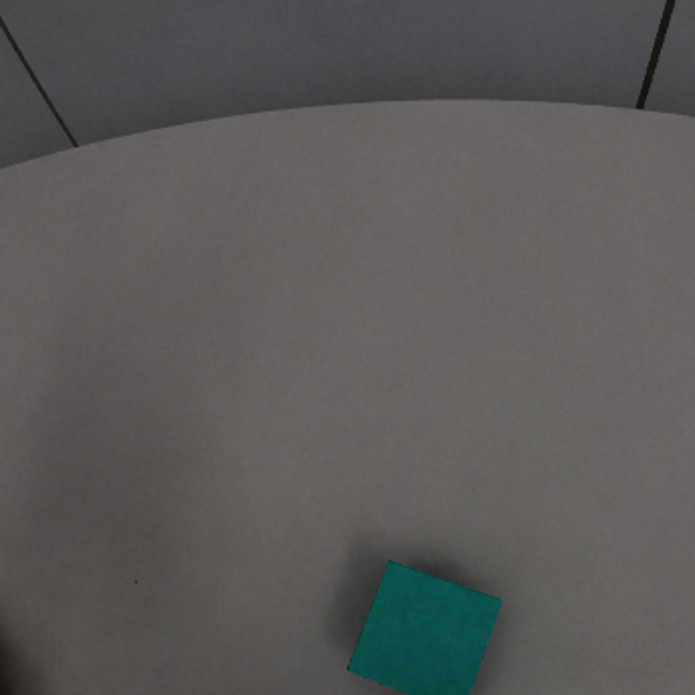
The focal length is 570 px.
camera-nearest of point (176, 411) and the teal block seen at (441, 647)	the teal block seen at (441, 647)
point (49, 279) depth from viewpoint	12.7in
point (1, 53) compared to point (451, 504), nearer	point (451, 504)
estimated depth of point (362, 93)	14.1in
